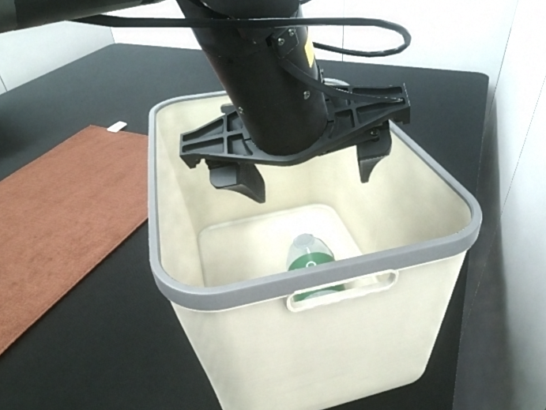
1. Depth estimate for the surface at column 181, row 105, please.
~54.4 centimeters.
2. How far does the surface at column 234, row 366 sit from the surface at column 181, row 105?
~34.0 centimeters.
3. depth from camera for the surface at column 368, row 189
~52.5 centimeters.
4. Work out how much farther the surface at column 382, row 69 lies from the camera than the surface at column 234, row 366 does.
~80.3 centimeters.
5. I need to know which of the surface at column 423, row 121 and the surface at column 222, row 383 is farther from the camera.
The surface at column 423, row 121.
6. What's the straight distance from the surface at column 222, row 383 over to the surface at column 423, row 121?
~71.6 centimeters.
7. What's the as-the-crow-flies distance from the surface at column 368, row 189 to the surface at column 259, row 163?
~26.0 centimeters.
